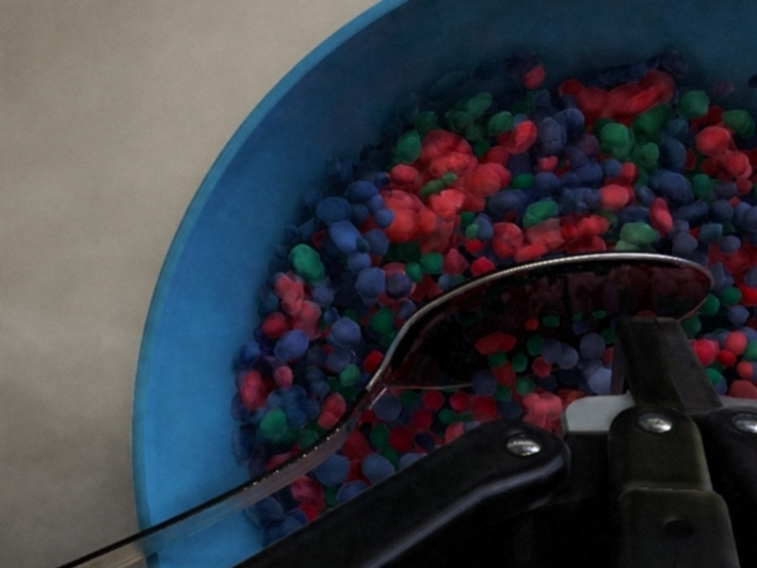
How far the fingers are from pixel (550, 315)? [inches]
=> 1
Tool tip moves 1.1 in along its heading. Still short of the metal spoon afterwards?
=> nope
